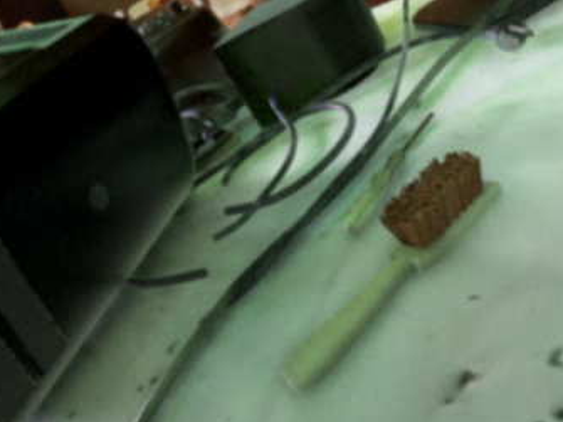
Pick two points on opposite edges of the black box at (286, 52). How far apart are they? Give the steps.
Physical size ≈ 15.8 cm
Edge pixels: (233, 86), (366, 2)
Size in the image = sqrt((366 - 233)^2 + (86 - 2)^2) = 157 px
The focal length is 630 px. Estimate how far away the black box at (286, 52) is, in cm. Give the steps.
Depth = focal length * physical size / size in the image = 630 * 15.8 / 157 = 63.4 cm
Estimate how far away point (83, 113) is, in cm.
42.0
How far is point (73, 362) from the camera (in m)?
0.421
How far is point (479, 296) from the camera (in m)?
0.278
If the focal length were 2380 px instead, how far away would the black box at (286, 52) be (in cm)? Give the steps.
Depth = focal length * physical size / size in the image = 2380 * 15.8 / 157 = 239.5 cm
